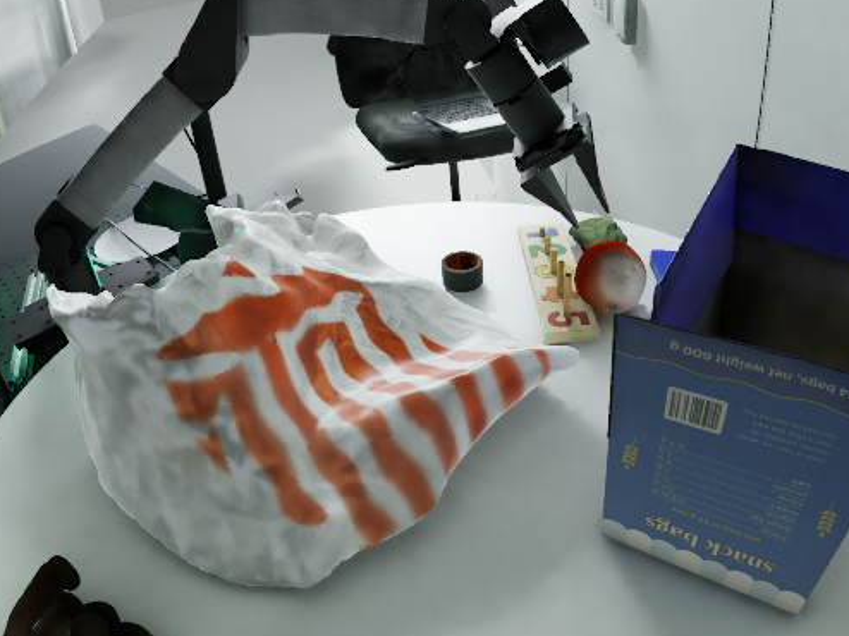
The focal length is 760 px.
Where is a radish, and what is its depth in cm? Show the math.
Position in the image: (602, 270)
Opposite edges: (575, 268), (642, 261)
Size in pixels = √((642 − 575)² + (268 − 261)²) = 67 px
Real size ≈ 6.9 cm
Distance from the camera = focal length × real size / size in pixels = 760 × 6.9 / 67 = 78.3 cm
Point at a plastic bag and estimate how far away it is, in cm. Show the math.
Position in the image: (284, 406)
Opposite edges: (184, 263), (431, 510)
Size in pixels = √((431 − 184)² + (510 − 263)²) = 349 px
Real size ≈ 26.6 cm
Distance from the camera = focal length × real size / size in pixels = 760 × 26.6 / 349 = 57.9 cm
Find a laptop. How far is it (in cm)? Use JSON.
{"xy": [470, 121], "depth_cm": 190.7}
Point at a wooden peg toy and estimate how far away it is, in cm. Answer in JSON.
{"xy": [564, 320], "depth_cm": 75.7}
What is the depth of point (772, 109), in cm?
111.9
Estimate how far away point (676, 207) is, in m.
1.569
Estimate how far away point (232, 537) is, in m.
0.542
